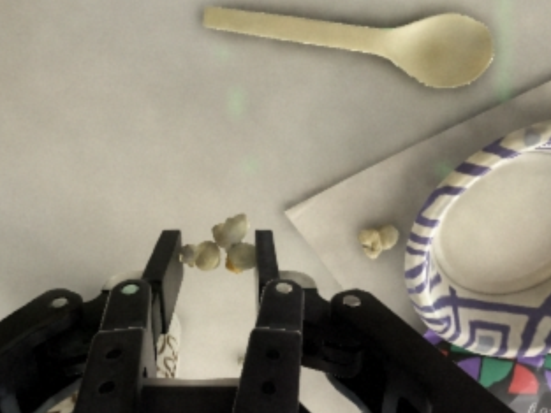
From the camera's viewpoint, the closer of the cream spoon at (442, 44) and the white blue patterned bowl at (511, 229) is the cream spoon.
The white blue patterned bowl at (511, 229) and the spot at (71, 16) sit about 0.286m from each other.
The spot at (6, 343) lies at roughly 0.093m from the camera.
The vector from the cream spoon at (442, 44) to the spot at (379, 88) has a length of 0.038m.
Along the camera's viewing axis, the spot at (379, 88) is 0.225m out.
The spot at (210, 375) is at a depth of 0.308m.
